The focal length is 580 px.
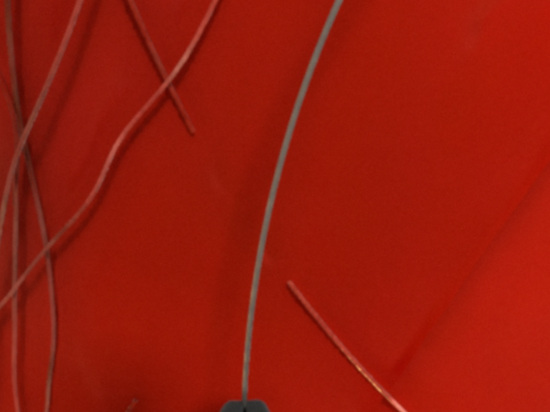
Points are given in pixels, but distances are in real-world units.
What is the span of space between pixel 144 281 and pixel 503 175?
0.080 metres

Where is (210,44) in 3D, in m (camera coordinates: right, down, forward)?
(-0.012, -0.031, 0.109)

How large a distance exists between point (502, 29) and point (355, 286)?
0.060 meters

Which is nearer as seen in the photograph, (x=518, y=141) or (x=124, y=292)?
(x=518, y=141)

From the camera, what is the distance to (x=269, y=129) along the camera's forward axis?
11.5 centimetres

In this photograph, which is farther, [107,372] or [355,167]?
[107,372]

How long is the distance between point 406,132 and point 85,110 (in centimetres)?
6.4

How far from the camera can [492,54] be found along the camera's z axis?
10.6 centimetres

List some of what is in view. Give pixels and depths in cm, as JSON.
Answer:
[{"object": "thin rod", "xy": [321, 324], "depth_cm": 13.0}]

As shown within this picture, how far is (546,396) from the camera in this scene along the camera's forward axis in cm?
14.0

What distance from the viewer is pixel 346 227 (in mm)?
123

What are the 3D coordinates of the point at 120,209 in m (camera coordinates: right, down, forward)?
(-0.033, 0.001, 0.124)

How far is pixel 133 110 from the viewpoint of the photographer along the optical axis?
0.115 meters

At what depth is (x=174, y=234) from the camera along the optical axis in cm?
12.6

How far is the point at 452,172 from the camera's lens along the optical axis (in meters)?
0.116

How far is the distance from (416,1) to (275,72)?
2.8cm

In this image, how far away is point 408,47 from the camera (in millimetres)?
107
